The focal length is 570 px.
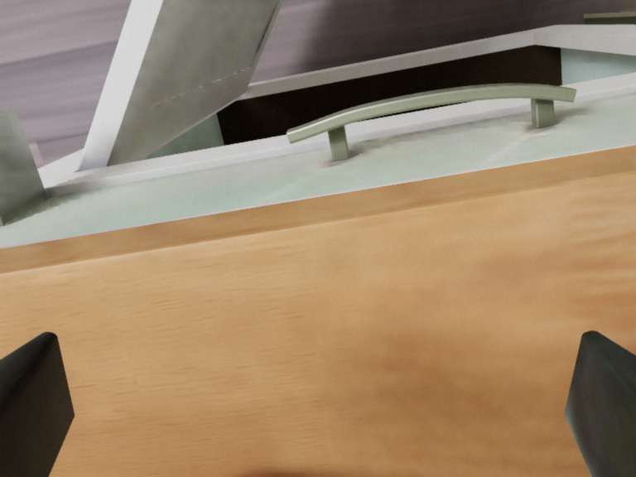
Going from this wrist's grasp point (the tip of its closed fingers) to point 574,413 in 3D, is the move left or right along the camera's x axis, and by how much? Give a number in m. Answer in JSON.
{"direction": "right", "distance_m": 0.040}

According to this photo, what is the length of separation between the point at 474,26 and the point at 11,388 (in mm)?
1041

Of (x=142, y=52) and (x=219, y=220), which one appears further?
(x=142, y=52)

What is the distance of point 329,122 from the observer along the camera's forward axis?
10.90 inches

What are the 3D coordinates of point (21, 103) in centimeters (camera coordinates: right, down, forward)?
(-56.5, -25.8, 108.7)

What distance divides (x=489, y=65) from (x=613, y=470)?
35.42 inches

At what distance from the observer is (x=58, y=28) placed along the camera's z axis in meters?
1.035

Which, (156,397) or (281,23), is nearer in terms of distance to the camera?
(156,397)

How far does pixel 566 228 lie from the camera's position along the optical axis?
137mm

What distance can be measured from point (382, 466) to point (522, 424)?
0.042 meters

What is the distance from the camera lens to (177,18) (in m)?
0.406

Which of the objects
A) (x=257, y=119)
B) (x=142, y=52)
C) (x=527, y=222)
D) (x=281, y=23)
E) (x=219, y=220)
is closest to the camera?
(x=527, y=222)

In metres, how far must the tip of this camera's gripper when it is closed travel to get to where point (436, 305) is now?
0.066

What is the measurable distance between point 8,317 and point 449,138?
8.73 inches

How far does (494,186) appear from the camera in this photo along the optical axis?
0.466 ft

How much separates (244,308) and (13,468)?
80 mm

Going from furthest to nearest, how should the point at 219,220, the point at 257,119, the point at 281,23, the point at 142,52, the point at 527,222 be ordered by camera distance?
the point at 281,23 > the point at 257,119 > the point at 142,52 > the point at 219,220 > the point at 527,222

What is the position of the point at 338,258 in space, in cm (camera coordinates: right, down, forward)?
(0.5, 0.5, 14.4)

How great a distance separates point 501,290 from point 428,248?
2.2cm

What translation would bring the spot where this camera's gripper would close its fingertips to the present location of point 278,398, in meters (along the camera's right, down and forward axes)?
(-0.011, 0.021, 0.071)

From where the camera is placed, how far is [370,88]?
916mm

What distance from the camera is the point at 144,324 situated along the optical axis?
0.506 ft

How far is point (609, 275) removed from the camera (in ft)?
0.463

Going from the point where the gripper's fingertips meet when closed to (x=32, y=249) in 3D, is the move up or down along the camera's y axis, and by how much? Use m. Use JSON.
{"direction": "up", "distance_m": 0.021}

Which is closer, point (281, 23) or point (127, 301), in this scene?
point (127, 301)

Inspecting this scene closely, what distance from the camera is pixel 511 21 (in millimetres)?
983

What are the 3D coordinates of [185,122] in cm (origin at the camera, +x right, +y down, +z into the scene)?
(-13.7, -12.0, 58.9)
